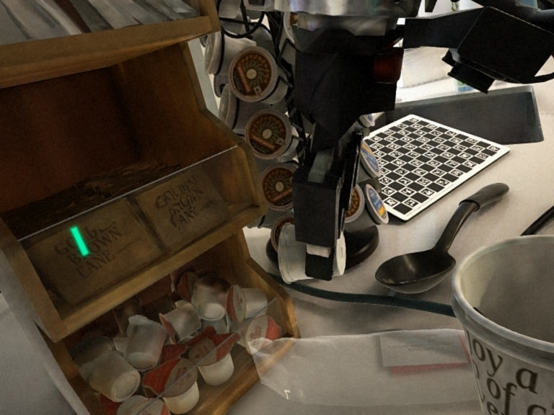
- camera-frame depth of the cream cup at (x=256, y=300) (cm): 34
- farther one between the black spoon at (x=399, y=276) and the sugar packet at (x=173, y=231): black spoon
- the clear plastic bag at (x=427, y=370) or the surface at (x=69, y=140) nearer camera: clear plastic bag at (x=427, y=370)
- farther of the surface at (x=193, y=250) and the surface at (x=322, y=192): surface at (x=193, y=250)
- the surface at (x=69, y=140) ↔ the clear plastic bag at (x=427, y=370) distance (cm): 36
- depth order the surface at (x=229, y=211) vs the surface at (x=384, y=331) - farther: surface at (x=384, y=331)
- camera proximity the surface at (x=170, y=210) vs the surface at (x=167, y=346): surface at (x=170, y=210)
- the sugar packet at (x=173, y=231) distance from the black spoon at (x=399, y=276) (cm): 24
